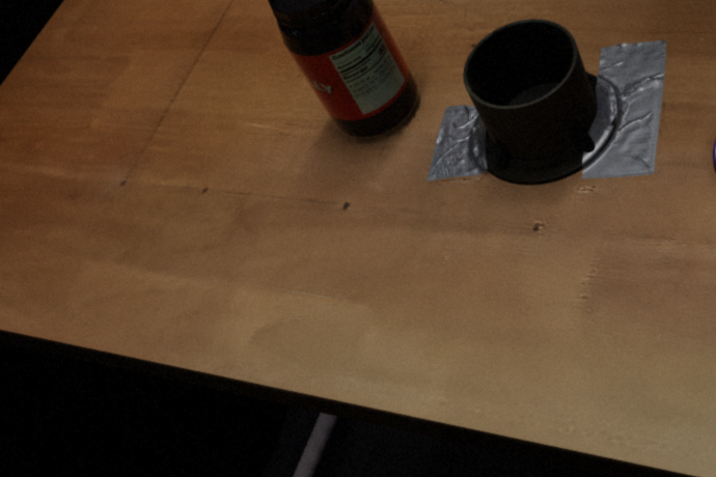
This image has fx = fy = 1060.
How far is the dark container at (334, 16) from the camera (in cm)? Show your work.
Physical span ≈ 7.1 cm
Opposite edges: (300, 70), (385, 23)
Span in pixels = sqrt((385 - 300)^2 + (70 - 23)^2) = 97 px
Distance = focal length * physical span / span in pixels = 1060 * 7.1 / 97 = 77.6 cm
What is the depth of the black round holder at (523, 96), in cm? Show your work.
Physical span ≈ 11.5 cm
Opposite edges: (515, 22), (556, 181)
Span in pixels = sqrt((556 - 515)^2 + (181 - 22)^2) = 164 px
Distance = focal length * physical span / span in pixels = 1060 * 11.5 / 164 = 74.3 cm
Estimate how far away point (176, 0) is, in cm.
102.0
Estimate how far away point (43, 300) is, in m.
0.827
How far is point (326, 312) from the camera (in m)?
0.723
